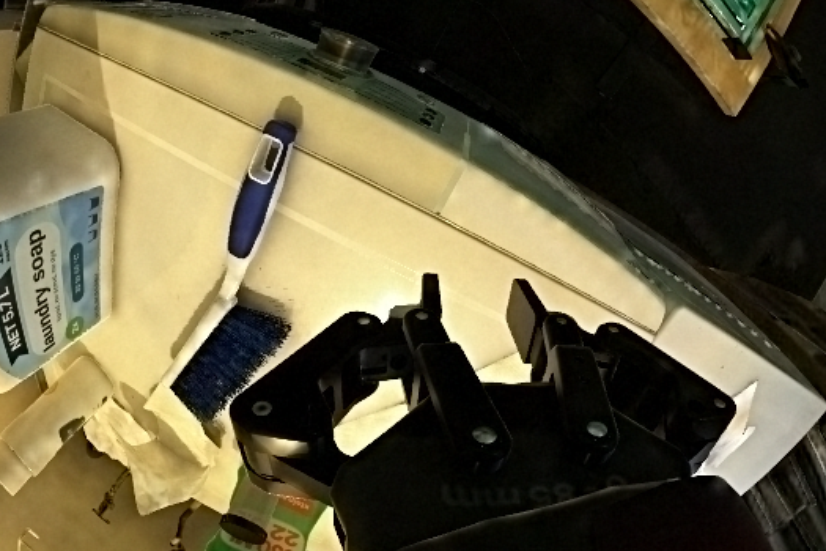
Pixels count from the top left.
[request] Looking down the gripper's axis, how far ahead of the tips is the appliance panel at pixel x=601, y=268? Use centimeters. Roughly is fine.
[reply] 8 cm.
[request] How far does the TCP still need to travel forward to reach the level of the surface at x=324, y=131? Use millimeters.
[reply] 89 mm.
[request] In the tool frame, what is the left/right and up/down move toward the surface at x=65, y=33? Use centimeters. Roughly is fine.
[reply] 36 cm to the left and 19 cm up.
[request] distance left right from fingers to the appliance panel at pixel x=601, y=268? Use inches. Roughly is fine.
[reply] 4 in to the right.
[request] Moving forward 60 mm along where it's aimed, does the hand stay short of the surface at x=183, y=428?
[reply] Yes.
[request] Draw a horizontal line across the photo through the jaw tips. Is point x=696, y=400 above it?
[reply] No.
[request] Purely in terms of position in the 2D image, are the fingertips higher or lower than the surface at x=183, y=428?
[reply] Higher.
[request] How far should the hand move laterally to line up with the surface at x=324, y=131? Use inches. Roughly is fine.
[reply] 3 in to the left.
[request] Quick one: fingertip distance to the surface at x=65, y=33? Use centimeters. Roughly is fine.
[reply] 42 cm.
